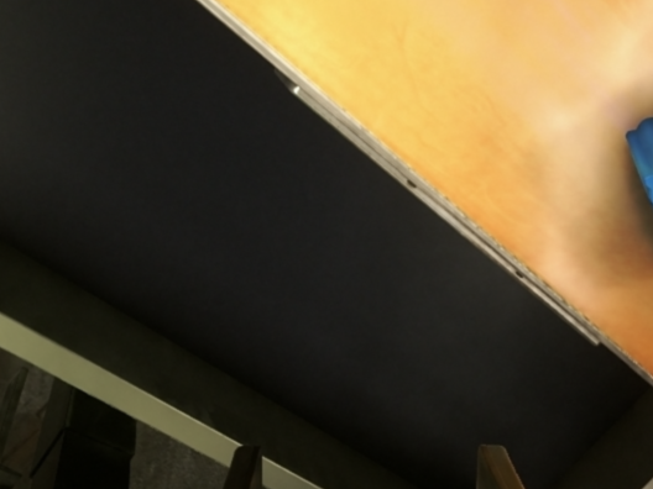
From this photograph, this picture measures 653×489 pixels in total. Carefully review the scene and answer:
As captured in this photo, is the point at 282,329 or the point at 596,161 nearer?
the point at 596,161

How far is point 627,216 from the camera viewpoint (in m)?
0.244

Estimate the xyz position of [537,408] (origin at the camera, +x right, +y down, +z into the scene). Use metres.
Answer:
(0.158, 0.123, 0.543)

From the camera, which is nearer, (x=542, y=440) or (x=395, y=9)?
(x=395, y=9)

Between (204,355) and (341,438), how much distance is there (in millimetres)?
121

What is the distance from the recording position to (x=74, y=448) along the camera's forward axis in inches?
27.12

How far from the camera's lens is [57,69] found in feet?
1.265

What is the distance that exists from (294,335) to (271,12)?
0.306m

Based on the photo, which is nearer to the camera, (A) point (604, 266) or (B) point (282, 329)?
(A) point (604, 266)

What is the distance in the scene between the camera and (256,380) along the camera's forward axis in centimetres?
48.3

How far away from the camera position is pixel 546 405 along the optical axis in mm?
544

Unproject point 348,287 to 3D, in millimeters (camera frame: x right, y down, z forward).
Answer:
(14, 28, 470)

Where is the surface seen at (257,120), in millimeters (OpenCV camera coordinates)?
(-39, -71, 417)

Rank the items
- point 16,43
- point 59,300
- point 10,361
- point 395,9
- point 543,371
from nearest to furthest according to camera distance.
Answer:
point 395,9 < point 16,43 < point 59,300 < point 543,371 < point 10,361

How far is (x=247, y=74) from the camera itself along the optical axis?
1.334 feet

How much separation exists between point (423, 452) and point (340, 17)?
1.330ft

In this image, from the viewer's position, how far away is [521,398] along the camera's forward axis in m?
0.536

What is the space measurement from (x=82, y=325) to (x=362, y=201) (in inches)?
6.99

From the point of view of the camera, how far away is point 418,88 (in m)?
0.212

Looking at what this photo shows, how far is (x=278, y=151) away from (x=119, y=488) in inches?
16.18

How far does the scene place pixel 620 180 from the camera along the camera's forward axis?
0.238 meters

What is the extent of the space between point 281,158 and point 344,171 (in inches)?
1.55

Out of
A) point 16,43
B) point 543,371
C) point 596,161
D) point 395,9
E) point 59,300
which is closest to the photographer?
point 395,9
